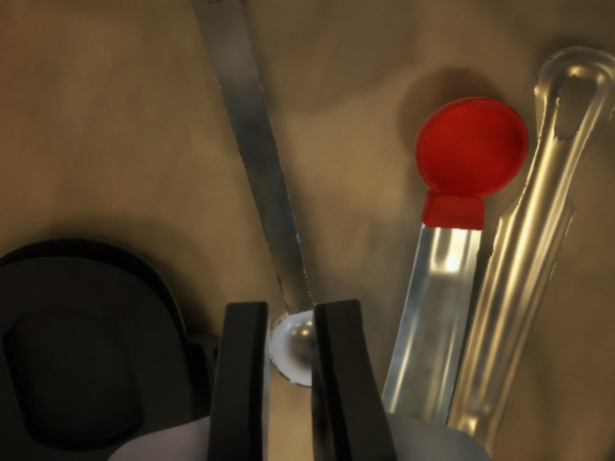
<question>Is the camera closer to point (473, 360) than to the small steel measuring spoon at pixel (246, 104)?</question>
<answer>no</answer>
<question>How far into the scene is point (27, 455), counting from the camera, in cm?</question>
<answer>It's roughly 19.3 cm from the lens.</answer>
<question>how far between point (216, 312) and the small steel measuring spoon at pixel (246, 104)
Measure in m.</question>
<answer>0.055 m or so.</answer>
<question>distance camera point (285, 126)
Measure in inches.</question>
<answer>7.1 in from the camera.</answer>
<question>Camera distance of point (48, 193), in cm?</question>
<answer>It's about 18.4 cm away.</answer>
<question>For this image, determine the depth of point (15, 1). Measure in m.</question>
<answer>About 0.167 m from the camera.</answer>
